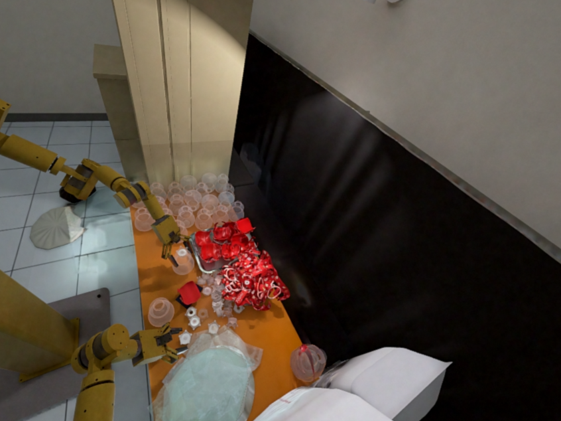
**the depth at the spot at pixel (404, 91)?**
76.7 centimeters.

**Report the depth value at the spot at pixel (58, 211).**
129.8 centimeters.

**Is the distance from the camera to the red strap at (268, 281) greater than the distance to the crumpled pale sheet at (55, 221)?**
No.

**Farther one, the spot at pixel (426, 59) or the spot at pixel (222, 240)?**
The spot at pixel (222, 240).

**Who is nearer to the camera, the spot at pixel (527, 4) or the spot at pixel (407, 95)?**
The spot at pixel (527, 4).

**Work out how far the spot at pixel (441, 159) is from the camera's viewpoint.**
73.0 centimeters.

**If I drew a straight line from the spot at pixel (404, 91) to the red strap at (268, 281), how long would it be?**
91.0 centimeters.

